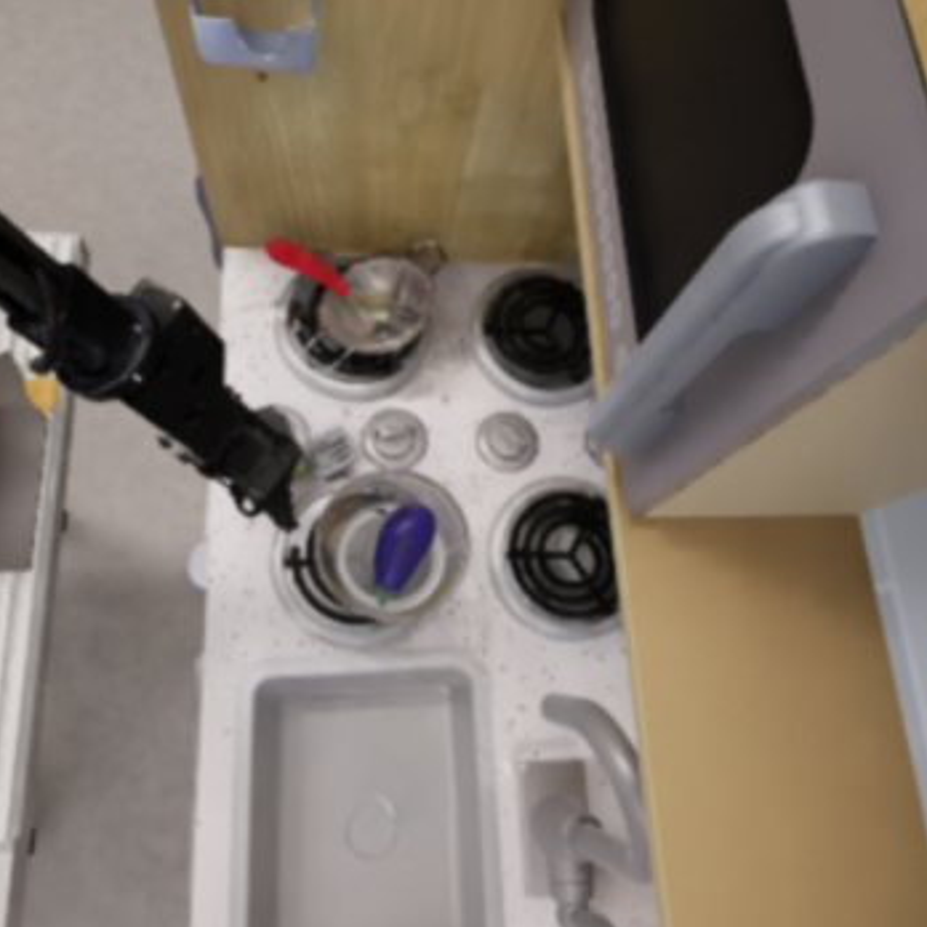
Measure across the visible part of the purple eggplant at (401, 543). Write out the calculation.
Actual size ≈ 7.4 cm
Edge pixels: (376, 596), (422, 503)
Apparent size = √((422 − 376)² + (596 − 503)²) = 104 px
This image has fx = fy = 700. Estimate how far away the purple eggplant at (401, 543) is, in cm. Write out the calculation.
Distance = focal length × actual size / apparent size = 700 × 7.4 / 104 = 49.8 cm
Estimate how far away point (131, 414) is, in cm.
117.0
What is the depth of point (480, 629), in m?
0.549
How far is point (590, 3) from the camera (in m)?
0.372
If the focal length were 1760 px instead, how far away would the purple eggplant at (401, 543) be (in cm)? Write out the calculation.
Distance = focal length × actual size / apparent size = 1760 × 7.4 / 104 = 125.2 cm
